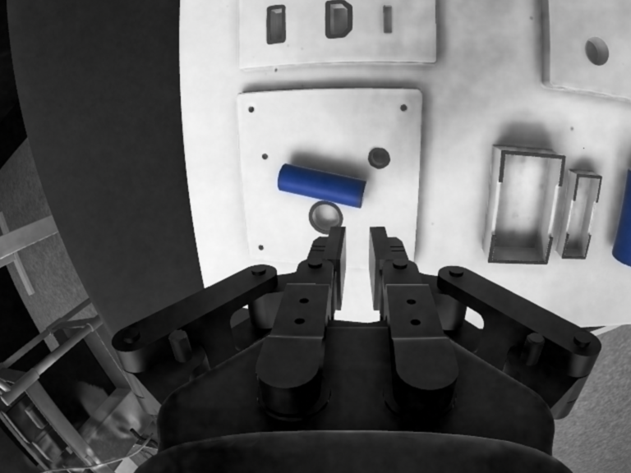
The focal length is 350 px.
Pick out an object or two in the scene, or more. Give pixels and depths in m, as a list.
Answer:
- cart [98,373]: 1.060 m
- blue peg [310,180]: 0.191 m

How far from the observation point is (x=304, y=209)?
0.216 meters

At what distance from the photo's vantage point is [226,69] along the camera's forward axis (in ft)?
0.663

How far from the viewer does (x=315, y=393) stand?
63 mm

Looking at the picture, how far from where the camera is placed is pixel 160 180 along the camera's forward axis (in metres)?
0.254

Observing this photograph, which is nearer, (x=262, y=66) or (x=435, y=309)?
(x=435, y=309)

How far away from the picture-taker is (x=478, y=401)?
0.196 ft

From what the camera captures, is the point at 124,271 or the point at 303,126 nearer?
the point at 303,126

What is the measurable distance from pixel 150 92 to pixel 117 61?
0.047 meters

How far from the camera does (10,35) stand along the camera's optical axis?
9.75 inches

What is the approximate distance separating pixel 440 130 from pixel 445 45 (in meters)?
0.050

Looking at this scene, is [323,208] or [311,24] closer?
[311,24]

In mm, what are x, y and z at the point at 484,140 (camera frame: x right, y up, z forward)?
(97, 54, 180)

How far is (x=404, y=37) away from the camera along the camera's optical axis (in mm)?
163

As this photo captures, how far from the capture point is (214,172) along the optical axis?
0.759ft

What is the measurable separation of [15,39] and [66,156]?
0.175 metres

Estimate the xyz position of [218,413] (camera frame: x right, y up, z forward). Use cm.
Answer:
(-1.9, -3.5, 6.2)

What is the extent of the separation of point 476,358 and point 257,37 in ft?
0.645
